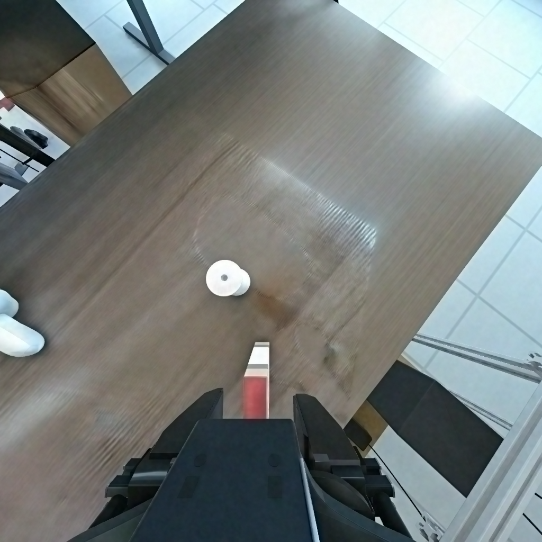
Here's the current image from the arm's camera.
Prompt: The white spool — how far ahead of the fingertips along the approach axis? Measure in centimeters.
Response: About 1.9 cm.

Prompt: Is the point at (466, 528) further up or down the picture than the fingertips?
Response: Down.

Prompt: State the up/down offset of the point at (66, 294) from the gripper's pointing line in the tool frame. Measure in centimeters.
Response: 7.2 cm up.

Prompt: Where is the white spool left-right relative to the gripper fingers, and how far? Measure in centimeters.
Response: 3.1 cm to the left.

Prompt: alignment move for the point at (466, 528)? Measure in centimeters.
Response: 20.8 cm to the right / 16.7 cm down.

